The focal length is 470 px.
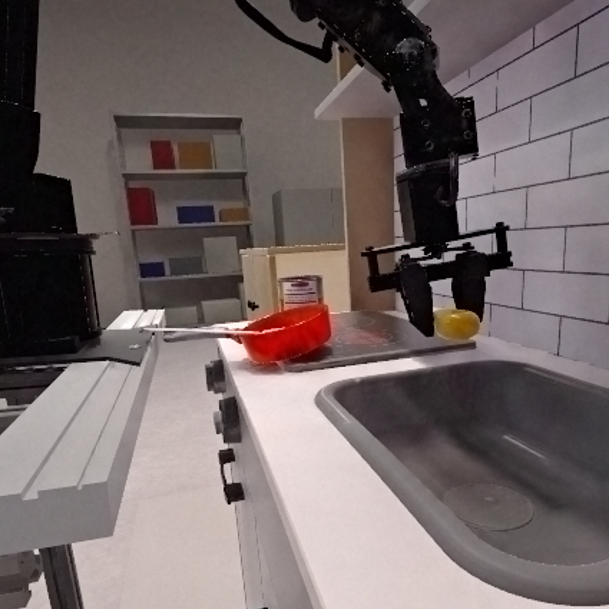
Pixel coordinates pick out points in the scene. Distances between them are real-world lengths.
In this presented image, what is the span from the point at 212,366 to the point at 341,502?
1.378 ft

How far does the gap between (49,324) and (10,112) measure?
0.472ft

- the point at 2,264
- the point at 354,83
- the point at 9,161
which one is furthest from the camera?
the point at 354,83

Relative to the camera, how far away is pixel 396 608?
129 mm

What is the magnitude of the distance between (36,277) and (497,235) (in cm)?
31.5

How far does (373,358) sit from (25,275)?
27.0 centimetres

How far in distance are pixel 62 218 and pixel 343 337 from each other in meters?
0.28

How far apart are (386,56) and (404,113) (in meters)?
0.03

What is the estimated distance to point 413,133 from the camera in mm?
291

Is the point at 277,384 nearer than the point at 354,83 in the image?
Yes

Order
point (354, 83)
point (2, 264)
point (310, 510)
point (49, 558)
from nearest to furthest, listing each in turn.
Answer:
point (310, 510)
point (2, 264)
point (49, 558)
point (354, 83)

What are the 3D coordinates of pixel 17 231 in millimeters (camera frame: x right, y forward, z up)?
(-197, 348, 48)

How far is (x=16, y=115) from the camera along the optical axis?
13.69 inches

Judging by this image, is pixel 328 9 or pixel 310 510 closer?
pixel 310 510

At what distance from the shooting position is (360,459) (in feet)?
0.74

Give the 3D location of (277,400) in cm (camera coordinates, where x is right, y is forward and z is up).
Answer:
(-1.8, 33.0, -6.9)

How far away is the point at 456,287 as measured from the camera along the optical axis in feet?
1.06

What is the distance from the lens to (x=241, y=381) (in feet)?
1.26

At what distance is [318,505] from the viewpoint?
0.19m

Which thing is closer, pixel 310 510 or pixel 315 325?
pixel 310 510

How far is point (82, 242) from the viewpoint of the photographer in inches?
14.26

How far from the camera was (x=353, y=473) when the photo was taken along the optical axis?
21.3cm

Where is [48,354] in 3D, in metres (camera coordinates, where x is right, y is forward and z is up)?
(-0.177, 0.338, -0.037)
